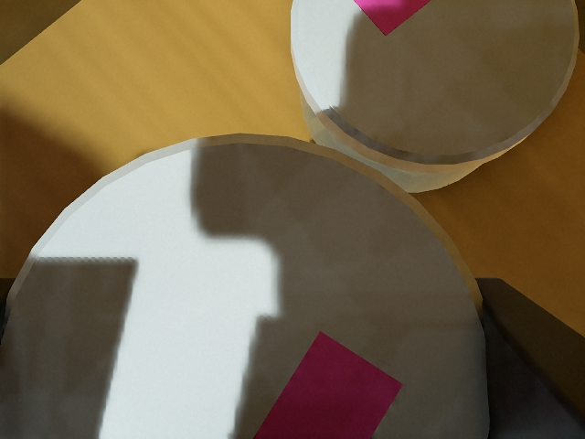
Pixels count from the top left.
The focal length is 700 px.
Between the spot at <234, 50> and the spot at <93, 282>, the one that comes first in depth is the spot at <93, 282>.
Looking at the spot at <377, 248> and the spot at <579, 155>, what sits nearer the lens is the spot at <377, 248>.
The spot at <12, 378> has a depth from the camera of 79 mm.
